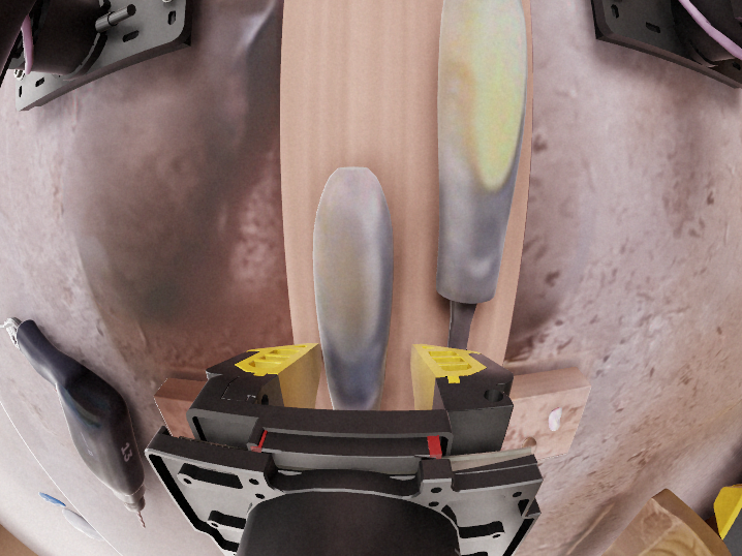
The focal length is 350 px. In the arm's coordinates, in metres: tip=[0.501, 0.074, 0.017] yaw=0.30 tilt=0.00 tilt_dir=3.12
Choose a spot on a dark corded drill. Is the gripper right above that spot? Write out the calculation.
Dark corded drill: pixel (107, 459)
Where the gripper would land: (366, 347)
Error right in the image ~ -0.271 m
Error up in the image ~ -0.168 m
Image right, in the arm's axes = (cos(yaw), sin(yaw)) = (cos(0.30), sin(0.30)) = (0.955, 0.296)
Image up, in the arm's axes = (-sin(yaw), cos(yaw)) = (-0.296, 0.955)
Move = error right * image right + error up * image up = -0.271 * (0.955, 0.296) + (-0.168) * (-0.296, 0.955) = (-0.209, -0.241) m
Goal = tip + move = (0.501, 0.074) + (-0.209, -0.241) = (0.292, -0.167) m
Length of the move = sqrt((-0.209)**2 + (-0.241)**2) = 0.319 m
Lined up (within 0.02 m)? 0.319 >= 0.02, so no
